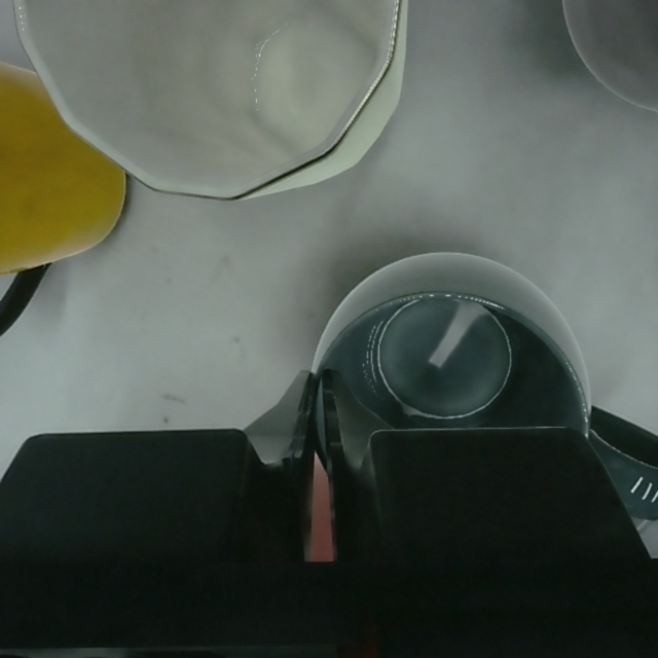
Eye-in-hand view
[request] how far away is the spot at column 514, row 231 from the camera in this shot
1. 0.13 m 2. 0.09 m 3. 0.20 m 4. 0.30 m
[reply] 3
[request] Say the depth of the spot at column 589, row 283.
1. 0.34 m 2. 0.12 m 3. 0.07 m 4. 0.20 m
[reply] 4
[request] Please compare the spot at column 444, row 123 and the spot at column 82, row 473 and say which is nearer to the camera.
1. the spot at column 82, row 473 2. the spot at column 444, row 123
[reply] 1
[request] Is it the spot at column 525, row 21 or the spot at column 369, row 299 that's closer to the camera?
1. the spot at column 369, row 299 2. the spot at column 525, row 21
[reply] 1
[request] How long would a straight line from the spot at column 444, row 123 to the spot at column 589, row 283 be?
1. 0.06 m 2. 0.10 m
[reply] 2
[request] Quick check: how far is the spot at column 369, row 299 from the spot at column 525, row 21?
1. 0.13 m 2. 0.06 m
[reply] 1
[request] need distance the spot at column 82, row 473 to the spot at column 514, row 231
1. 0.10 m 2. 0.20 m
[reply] 2
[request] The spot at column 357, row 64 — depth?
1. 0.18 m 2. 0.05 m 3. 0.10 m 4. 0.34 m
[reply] 1
